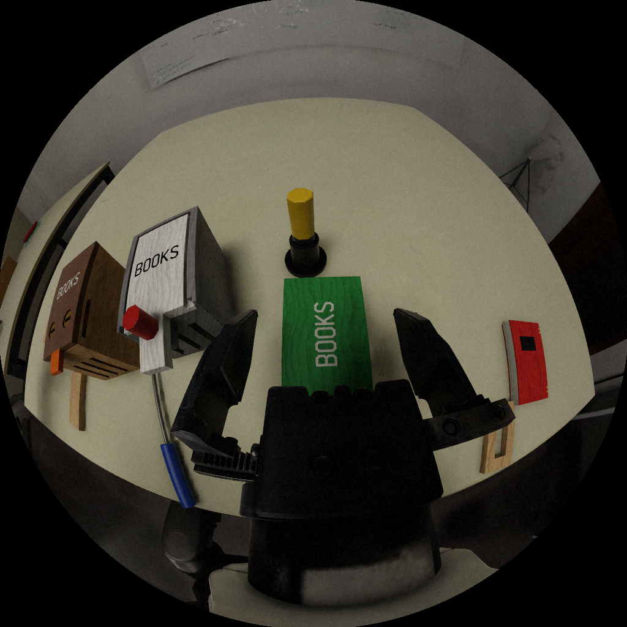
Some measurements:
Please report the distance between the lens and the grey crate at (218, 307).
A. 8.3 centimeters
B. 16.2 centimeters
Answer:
B. 16.2 centimeters
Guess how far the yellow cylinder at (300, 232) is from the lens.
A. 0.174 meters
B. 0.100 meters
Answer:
A. 0.174 meters
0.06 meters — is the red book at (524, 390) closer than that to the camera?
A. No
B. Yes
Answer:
A. No
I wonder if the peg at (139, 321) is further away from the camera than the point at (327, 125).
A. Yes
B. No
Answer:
B. No
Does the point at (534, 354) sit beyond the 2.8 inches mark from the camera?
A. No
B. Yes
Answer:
B. Yes
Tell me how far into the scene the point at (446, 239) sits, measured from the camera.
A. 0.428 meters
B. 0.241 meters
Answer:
B. 0.241 meters
